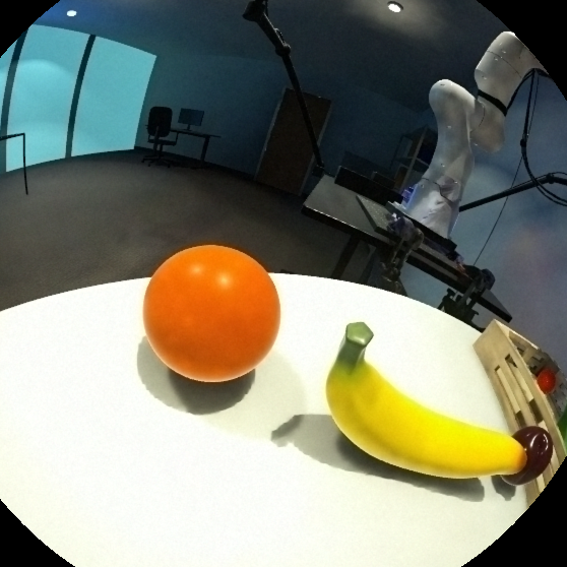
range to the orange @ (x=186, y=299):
3 inches
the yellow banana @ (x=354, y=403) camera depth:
3 inches
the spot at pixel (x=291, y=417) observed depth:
5 inches
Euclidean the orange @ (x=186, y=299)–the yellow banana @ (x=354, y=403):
3 inches
